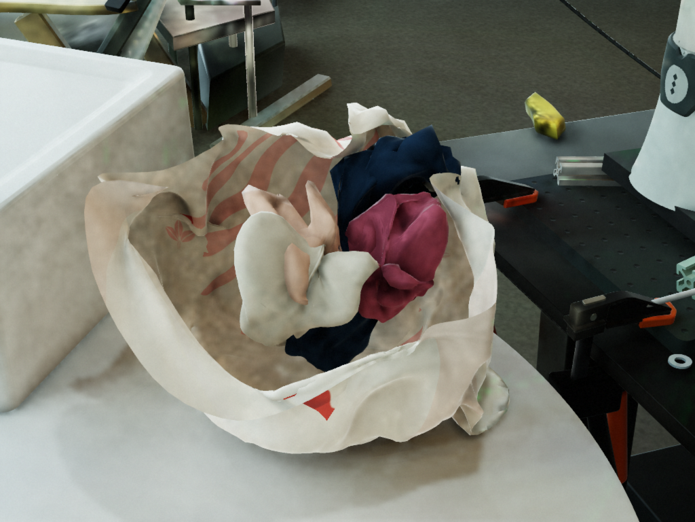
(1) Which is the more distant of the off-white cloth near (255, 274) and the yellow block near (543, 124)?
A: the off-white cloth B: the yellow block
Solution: B
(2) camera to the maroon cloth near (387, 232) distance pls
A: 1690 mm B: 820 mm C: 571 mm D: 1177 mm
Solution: B
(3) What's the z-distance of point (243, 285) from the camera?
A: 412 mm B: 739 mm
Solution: B
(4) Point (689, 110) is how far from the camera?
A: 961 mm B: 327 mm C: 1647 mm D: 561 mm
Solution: A
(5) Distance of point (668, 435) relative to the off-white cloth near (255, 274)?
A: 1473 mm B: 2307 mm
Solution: A
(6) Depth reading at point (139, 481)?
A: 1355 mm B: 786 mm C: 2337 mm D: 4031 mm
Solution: B
